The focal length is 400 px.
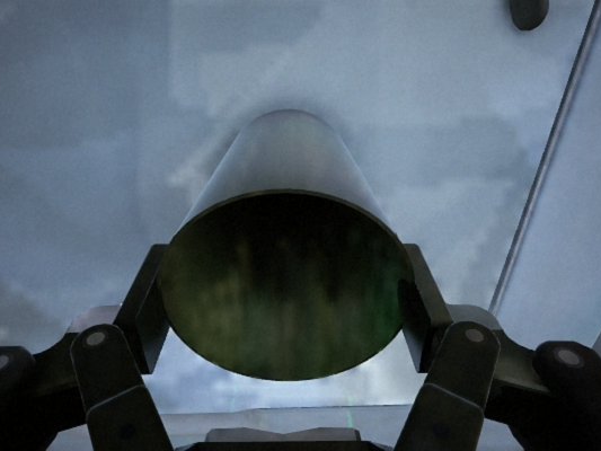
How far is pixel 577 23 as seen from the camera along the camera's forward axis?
7.18 inches

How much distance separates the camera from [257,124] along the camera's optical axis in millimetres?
167

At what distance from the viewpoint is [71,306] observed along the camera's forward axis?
0.252m

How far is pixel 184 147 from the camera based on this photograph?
197 millimetres

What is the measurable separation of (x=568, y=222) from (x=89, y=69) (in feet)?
0.886

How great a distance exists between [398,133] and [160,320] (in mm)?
143

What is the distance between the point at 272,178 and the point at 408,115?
11.7 cm

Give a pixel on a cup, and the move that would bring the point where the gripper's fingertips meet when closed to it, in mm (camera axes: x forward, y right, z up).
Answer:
(248,303), offset (15, -16, -23)

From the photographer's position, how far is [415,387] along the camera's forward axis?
32.1cm

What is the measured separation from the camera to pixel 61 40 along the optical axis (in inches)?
6.66

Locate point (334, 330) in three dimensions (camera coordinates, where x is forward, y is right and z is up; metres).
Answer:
(0.150, 0.013, -0.039)

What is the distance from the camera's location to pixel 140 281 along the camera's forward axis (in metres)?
0.112

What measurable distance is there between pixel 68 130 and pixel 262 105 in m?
0.095

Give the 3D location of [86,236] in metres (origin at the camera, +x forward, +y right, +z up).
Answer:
(0.223, -0.121, -0.006)

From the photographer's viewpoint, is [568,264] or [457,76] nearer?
[457,76]

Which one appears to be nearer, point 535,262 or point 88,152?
point 88,152

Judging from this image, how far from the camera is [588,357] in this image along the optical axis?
0.294 feet

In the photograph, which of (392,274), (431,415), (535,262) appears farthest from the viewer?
(535,262)
